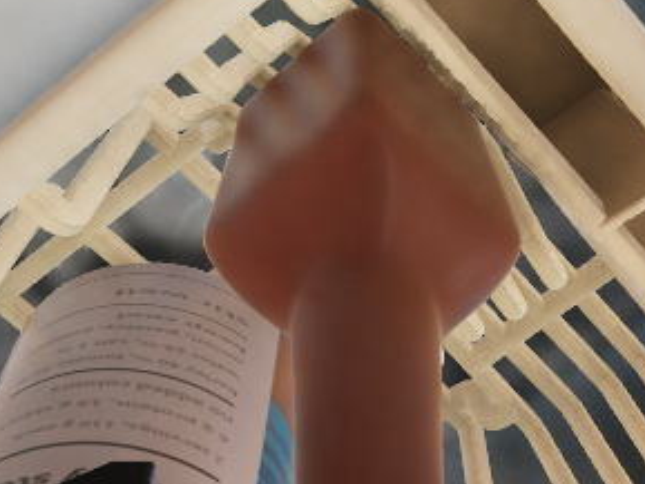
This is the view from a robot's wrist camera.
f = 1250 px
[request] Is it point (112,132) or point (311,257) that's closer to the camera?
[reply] point (311,257)
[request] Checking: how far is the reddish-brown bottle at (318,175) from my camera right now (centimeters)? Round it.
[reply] roughly 16 cm
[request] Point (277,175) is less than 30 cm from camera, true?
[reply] yep
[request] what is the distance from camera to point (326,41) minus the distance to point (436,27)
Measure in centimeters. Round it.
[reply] roughly 3 cm
